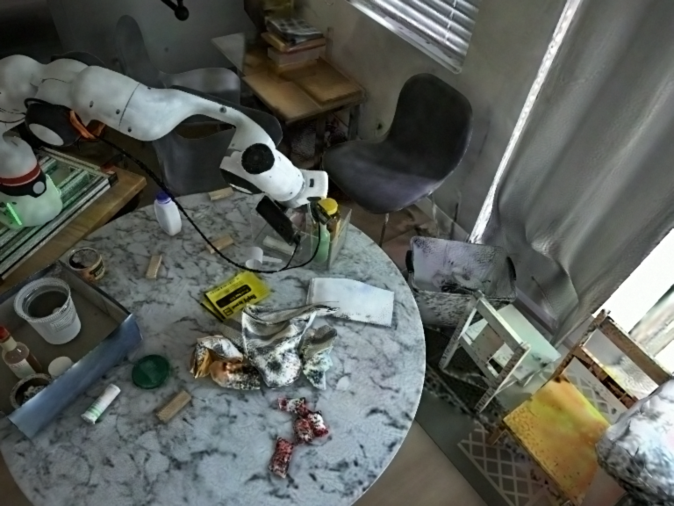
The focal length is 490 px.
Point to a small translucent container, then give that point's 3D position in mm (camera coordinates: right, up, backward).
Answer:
(254, 252), at (-231, 1, -1374)

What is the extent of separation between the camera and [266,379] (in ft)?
3.836

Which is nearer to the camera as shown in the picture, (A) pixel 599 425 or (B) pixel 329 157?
(A) pixel 599 425

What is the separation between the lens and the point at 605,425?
1.717 metres

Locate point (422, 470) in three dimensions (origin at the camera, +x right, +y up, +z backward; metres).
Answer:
(0.313, -0.795, -1.789)

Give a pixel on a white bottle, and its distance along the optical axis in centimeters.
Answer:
(164, 211), 137.1 centimeters

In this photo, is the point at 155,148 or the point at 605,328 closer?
the point at 605,328

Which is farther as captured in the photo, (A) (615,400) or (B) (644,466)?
(A) (615,400)

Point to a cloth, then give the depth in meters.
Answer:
[262, 343], 1.166 meters

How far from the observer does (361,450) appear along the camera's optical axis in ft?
3.546

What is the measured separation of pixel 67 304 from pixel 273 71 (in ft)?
6.118

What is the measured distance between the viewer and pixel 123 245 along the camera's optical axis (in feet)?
4.628

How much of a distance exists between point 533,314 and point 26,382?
6.621 ft

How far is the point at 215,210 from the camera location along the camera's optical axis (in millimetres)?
1535

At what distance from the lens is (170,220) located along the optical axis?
1394mm

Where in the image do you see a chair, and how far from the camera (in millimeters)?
[423,118], 2206 millimeters

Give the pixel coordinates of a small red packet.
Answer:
(316, 422)

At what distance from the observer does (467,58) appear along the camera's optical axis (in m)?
2.059

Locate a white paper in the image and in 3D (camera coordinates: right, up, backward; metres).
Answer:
[370,301], at (0.092, -0.133, -1.333)

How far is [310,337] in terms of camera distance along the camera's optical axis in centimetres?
121.8

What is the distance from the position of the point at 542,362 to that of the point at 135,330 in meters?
1.414

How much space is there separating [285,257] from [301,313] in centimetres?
19.9

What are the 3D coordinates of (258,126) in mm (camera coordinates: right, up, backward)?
(-172, 276, -1070)
